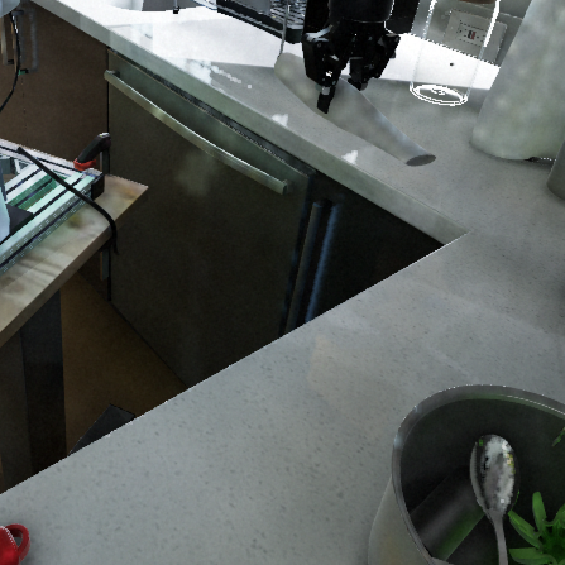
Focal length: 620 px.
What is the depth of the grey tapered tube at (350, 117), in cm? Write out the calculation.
True size ≈ 4.8 cm
Endpoints: (343, 129), (364, 96)
Apparent size = √((364 − 343)² + (129 − 96)²) = 39 px
Distance = focal length × true size / apparent size = 620 × 4.8 / 39 = 76.3 cm
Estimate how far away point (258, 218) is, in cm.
110.6
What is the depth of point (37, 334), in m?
0.923
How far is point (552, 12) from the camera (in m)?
0.860
